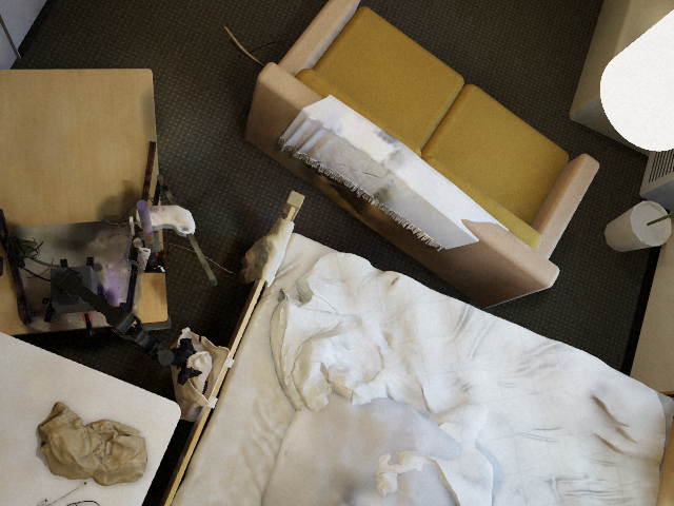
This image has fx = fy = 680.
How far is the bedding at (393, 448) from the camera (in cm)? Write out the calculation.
True size: about 74.5 cm
Edges: (279, 448), (462, 448)
Size in pixels = 462 - 279 = 183 px
Depth = focal length * true size / size in pixels = 680 * 74.5 / 183 = 276.8 cm
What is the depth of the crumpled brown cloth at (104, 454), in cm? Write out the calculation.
True size: about 38.5 cm
Edges: (37, 431), (145, 469)
Size in pixels = sqrt((145 - 37)^2 + (469 - 431)^2) = 114 px
Depth = focal length * true size / size in pixels = 680 * 38.5 / 114 = 229.6 cm
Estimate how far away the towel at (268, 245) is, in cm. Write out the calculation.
True size: about 29.3 cm
Edges: (253, 281), (280, 218)
Size in pixels = sqrt((280 - 253)^2 + (281 - 218)^2) = 69 px
Depth = focal length * true size / size in pixels = 680 * 29.3 / 69 = 288.8 cm
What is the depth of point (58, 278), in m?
2.394
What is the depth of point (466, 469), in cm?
273.5
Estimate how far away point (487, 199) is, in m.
3.212
